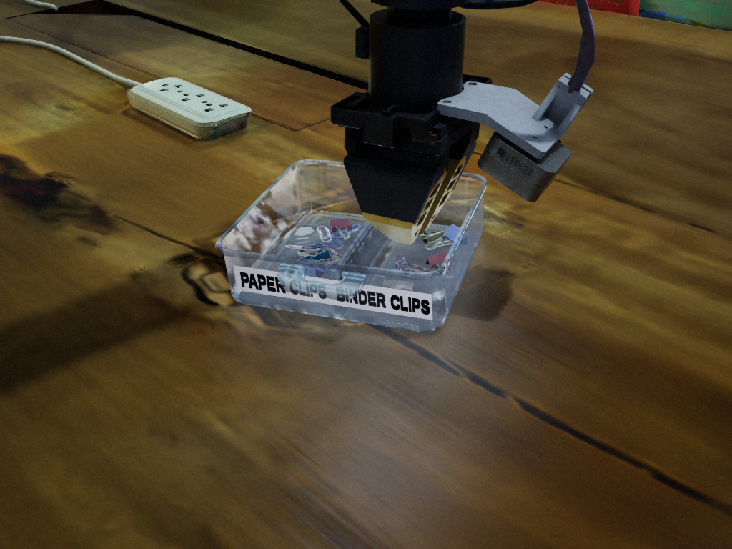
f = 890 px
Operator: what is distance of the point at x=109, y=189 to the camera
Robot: around 73.2 centimetres
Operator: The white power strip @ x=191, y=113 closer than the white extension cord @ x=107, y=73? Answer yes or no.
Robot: yes
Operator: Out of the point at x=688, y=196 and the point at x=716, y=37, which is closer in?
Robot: the point at x=688, y=196
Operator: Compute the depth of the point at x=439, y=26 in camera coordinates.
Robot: around 50.6 centimetres
